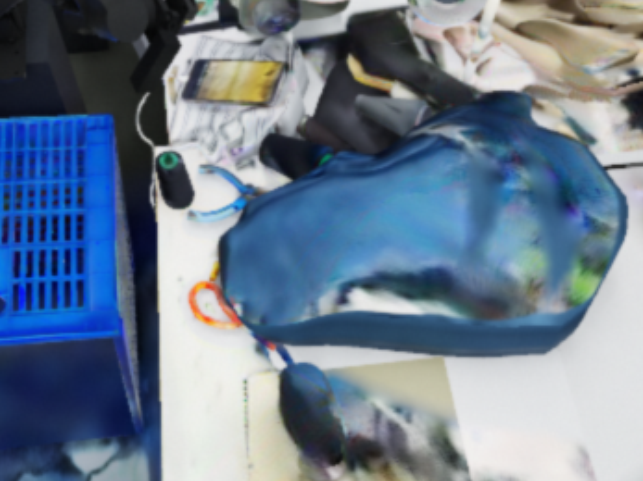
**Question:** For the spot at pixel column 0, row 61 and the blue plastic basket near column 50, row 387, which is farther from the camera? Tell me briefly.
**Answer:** I'd go with the blue plastic basket near column 50, row 387.

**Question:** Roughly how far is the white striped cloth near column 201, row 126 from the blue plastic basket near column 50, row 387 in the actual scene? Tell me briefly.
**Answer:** That's roughly 0.85 meters.

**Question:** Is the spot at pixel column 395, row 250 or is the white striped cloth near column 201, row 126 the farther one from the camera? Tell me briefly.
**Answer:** The white striped cloth near column 201, row 126 is farther.

